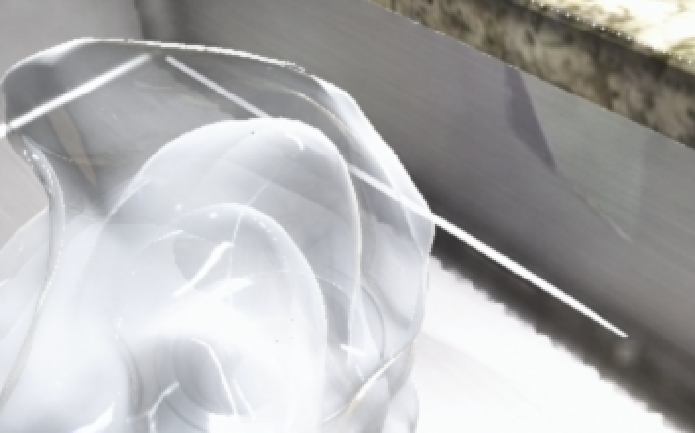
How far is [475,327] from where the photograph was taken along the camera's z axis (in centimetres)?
46.8

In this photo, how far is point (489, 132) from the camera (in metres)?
0.447

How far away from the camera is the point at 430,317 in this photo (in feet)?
1.564

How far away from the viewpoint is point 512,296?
478mm

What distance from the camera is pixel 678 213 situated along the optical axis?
38.0 cm
